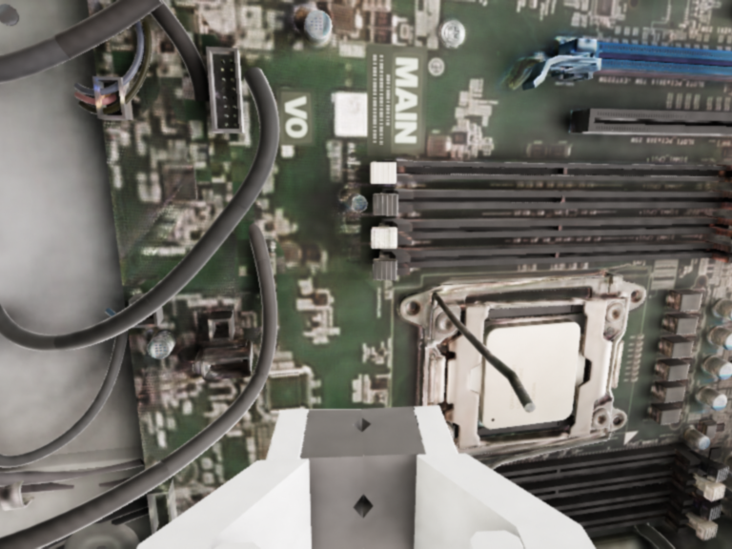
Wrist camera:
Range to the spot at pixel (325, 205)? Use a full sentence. In this image, the depth of the spot at pixel (325, 205) is roughly 160 millimetres.
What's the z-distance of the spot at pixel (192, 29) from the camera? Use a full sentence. The spot at pixel (192, 29) sits 142 millimetres from the camera.
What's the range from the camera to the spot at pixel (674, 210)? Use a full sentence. Measured from the camera, the spot at pixel (674, 210) is 183 millimetres away.
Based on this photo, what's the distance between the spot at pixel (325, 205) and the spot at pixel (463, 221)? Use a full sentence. The segment joining the spot at pixel (325, 205) and the spot at pixel (463, 221) has a length of 48 millimetres.
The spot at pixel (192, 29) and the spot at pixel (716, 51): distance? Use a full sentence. The 3D distance between the spot at pixel (192, 29) and the spot at pixel (716, 51) comes to 174 millimetres.
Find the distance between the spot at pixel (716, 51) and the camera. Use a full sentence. The spot at pixel (716, 51) is at a depth of 160 millimetres.
